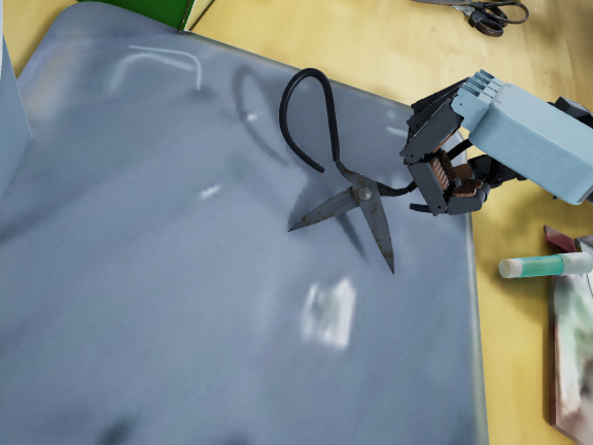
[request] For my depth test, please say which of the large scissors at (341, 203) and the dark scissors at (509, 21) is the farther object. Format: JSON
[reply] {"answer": "dark scissors"}
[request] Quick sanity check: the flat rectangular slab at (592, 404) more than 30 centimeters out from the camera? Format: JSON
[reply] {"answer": true}
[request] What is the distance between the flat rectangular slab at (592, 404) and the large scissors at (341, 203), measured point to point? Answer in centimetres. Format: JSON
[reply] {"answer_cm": 30.8}
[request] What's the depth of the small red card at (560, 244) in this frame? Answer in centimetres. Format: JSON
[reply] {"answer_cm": 52.3}
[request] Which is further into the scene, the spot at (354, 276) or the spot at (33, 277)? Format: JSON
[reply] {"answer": "spot at (354, 276)"}
